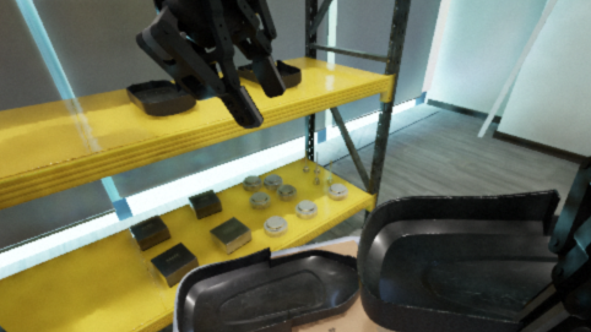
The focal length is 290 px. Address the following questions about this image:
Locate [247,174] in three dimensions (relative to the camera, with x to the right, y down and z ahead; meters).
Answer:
(-0.323, 0.067, 1.947)

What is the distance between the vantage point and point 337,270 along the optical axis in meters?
0.524

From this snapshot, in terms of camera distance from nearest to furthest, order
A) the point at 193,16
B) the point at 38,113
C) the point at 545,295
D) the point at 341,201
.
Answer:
the point at 545,295, the point at 193,16, the point at 38,113, the point at 341,201

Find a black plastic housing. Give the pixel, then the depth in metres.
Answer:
(204, 303), 0.467 metres

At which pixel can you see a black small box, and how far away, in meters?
(146,234), 1.062 meters

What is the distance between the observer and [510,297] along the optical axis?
0.215 m

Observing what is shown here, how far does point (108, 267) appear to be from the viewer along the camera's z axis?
1.002m

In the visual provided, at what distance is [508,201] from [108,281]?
3.711 feet

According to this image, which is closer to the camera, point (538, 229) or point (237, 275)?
point (538, 229)

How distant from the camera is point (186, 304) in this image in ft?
1.512

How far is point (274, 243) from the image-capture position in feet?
3.540

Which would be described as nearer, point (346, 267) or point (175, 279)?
point (346, 267)

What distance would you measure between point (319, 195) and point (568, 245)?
1.193 meters

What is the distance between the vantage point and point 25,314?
854 mm

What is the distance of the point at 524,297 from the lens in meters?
0.213

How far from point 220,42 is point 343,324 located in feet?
1.399

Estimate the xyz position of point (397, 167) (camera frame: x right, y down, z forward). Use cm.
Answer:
(70.6, 1.8, 197.3)

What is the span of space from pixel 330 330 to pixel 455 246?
258 mm

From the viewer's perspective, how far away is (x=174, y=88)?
895 millimetres
